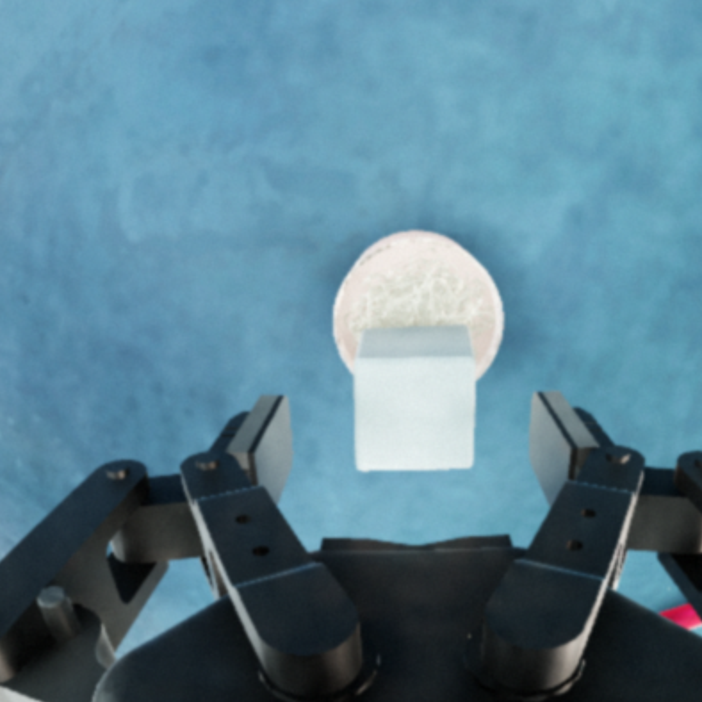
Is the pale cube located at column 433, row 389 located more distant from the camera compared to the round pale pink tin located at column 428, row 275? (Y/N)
N

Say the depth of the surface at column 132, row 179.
22.7 centimeters

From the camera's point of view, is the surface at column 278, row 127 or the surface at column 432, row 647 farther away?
The surface at column 278, row 127

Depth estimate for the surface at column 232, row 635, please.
6.8 centimeters

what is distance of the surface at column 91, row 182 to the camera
22.9 centimeters

